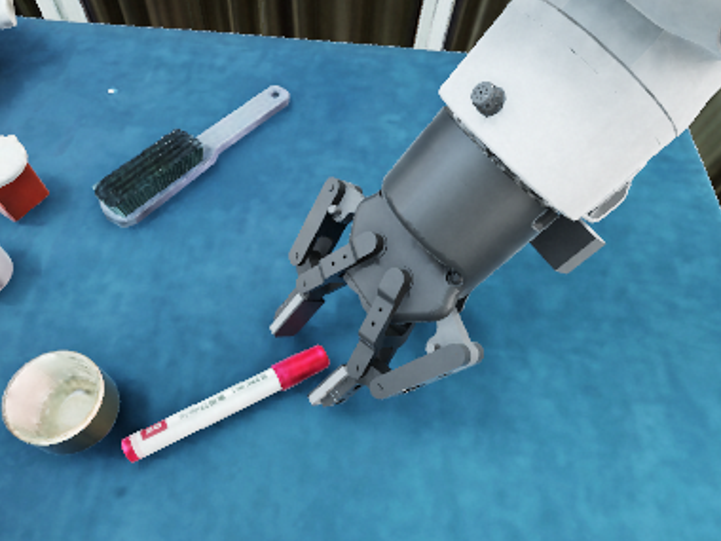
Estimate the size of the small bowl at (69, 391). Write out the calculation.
Physical size: about 6.6 cm
Edges: (15, 372), (107, 434)
Size in the image = sqrt((107 - 15)^2 + (434 - 372)^2) = 111 px
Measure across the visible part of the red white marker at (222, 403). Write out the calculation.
Physical size: about 10.4 cm
Edges: (125, 452), (276, 376)
Size in the image = sqrt((276 - 125)^2 + (452 - 376)^2) = 169 px
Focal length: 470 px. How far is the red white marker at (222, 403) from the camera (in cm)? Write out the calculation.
Distance from the camera = focal length * physical size / size in the image = 470 * 10.4 / 169 = 28.9 cm
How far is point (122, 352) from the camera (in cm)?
33.6
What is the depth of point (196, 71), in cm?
47.6
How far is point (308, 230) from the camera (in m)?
0.290
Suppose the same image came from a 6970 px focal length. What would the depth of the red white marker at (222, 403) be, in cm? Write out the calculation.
Distance from the camera = focal length * physical size / size in the image = 6970 * 10.4 / 169 = 428.9 cm
